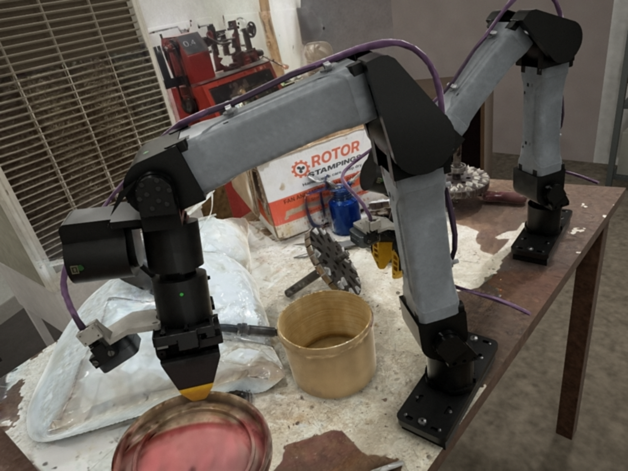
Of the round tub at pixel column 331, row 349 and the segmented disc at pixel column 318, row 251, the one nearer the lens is the round tub.
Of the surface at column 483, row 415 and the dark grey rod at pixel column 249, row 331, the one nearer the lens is the dark grey rod at pixel column 249, row 331.
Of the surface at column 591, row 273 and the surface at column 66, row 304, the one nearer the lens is the surface at column 66, row 304.
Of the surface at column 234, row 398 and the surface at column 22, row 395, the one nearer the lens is the surface at column 234, row 398.
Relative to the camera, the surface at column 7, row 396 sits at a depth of 81.8 cm.
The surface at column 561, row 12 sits 77.4 cm from the camera.
